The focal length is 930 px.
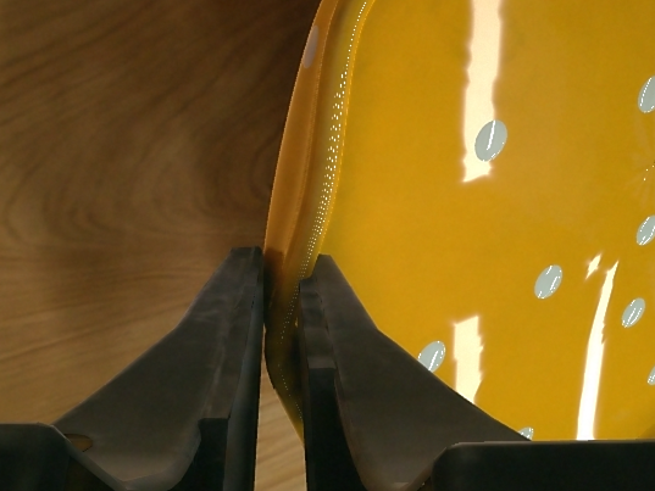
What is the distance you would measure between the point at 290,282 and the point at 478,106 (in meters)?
0.050

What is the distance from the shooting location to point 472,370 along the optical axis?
190mm

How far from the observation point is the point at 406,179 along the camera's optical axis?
0.157 meters

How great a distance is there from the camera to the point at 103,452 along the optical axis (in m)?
0.072

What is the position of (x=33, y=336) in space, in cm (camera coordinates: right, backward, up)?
(-6.1, -19.2, -1.9)

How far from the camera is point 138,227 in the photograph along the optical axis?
0.633 feet

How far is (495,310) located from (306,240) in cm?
6.9

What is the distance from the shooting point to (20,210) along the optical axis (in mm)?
176

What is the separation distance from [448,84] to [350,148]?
0.80 inches

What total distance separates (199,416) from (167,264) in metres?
0.121

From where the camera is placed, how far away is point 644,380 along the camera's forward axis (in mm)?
231

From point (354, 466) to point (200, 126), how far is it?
12.6 cm

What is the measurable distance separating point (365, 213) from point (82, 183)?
60 mm

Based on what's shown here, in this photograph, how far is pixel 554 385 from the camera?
0.686ft

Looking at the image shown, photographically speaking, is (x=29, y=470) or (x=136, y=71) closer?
(x=29, y=470)

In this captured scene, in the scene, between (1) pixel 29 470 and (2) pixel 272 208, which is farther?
(2) pixel 272 208

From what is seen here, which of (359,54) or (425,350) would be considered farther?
(425,350)

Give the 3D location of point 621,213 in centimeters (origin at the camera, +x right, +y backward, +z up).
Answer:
(6.1, -19.5, 0.7)

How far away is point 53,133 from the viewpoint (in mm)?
172

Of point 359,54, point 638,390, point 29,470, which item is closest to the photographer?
point 29,470

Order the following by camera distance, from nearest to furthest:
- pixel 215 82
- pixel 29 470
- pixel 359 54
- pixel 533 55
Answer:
pixel 29 470
pixel 359 54
pixel 533 55
pixel 215 82

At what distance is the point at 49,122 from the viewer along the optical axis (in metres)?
0.171

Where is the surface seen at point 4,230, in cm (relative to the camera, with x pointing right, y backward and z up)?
(-6.2, -17.7, 0.3)
